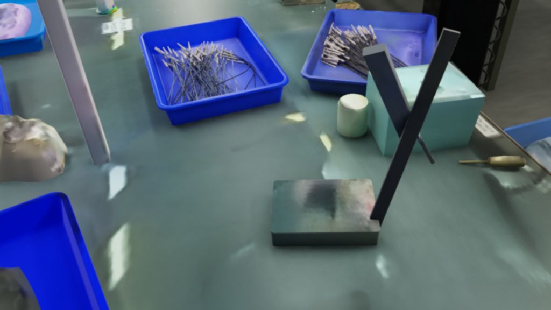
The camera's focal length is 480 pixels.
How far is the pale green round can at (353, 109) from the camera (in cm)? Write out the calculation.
True span ~ 8.1 cm
Opposite edges: (352, 137), (354, 93)
Apparent span = sqrt((354 - 352)**2 + (137 - 93)**2) = 44 px
Depth = focal length * true span / apparent span = 480 * 8.1 / 44 = 88.4 cm
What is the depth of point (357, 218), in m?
0.69
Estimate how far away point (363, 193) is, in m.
0.72
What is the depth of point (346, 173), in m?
0.81
